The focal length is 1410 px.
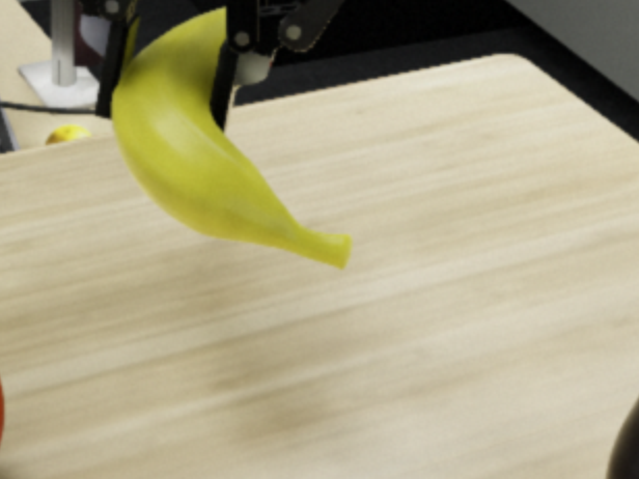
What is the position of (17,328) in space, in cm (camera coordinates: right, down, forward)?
(-12.1, 3.6, 55.5)

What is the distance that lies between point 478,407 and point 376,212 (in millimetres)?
133

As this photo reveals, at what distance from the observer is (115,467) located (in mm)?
498

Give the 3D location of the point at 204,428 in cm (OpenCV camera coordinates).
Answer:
(-4.2, 7.0, 52.0)

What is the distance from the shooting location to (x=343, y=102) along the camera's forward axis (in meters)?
0.729

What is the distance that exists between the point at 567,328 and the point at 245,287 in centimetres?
13.3

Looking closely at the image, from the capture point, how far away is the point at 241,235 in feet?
1.612

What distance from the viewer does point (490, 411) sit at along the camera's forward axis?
0.545 m

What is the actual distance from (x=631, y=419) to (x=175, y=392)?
0.867ft

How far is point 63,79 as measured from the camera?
1.180 meters

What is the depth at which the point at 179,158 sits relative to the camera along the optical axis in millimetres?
492

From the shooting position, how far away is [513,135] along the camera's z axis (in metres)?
0.717

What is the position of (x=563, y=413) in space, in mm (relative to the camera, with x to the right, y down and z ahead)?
(92, 67, 549)

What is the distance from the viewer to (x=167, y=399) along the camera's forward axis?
53.0cm

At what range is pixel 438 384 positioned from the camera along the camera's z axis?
1.821 feet
